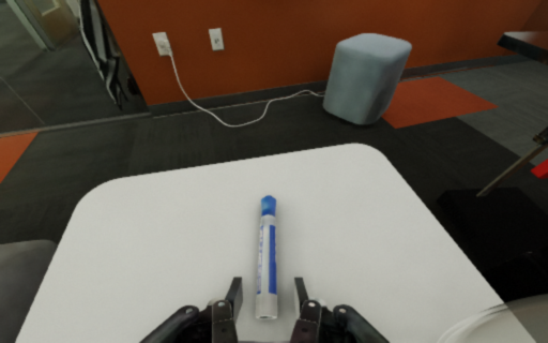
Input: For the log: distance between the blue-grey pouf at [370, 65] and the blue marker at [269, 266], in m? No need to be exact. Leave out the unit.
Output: 1.30
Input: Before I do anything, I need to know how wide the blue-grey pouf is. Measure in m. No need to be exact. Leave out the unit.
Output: 0.44
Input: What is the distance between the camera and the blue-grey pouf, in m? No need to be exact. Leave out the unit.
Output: 1.17
